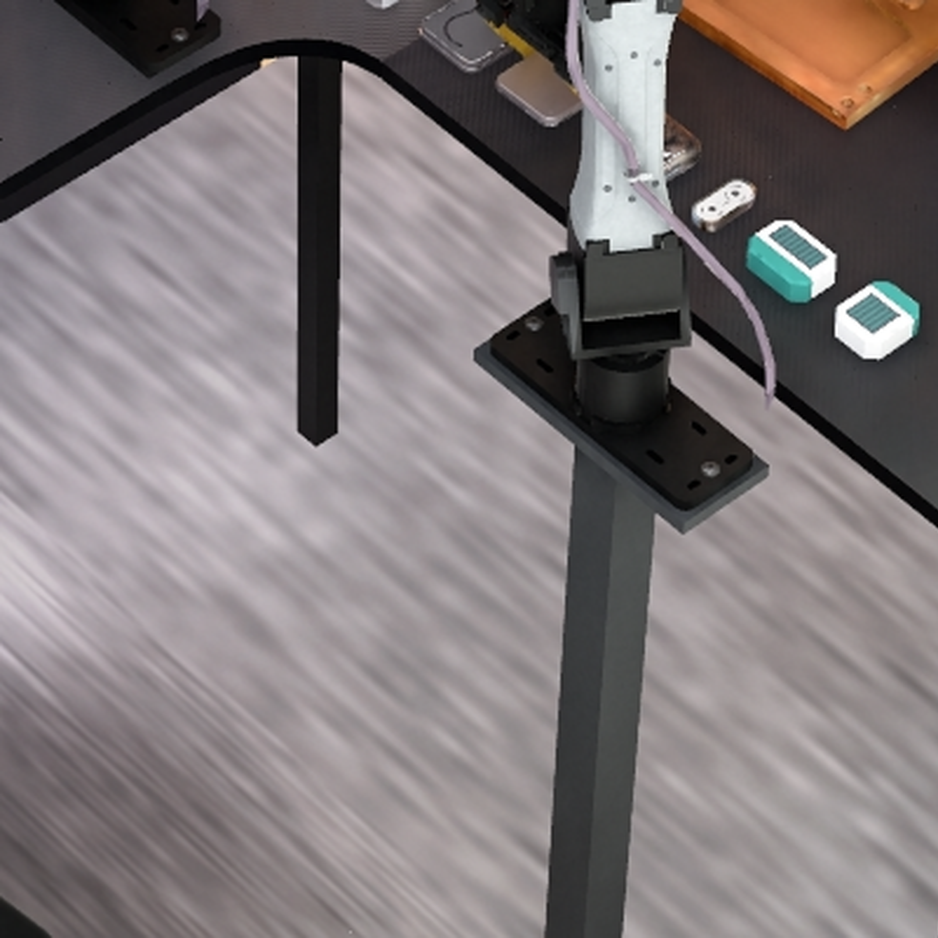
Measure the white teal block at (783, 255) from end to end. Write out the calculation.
Actual size: about 6.1 cm
Endpoints: (757, 234), (825, 288)
Size in pixels = sqrt((825 - 757)^2 + (288 - 234)^2) = 87 px
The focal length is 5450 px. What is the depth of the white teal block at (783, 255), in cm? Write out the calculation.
Distance = focal length * actual size / size in pixels = 5450 * 6.1 / 87 = 382.1 cm
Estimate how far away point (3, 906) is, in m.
3.772
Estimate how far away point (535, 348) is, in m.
3.736
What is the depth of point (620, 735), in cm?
396.3
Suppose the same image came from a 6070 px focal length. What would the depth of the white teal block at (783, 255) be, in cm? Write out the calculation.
Distance = focal length * actual size / size in pixels = 6070 * 6.1 / 87 = 425.6 cm
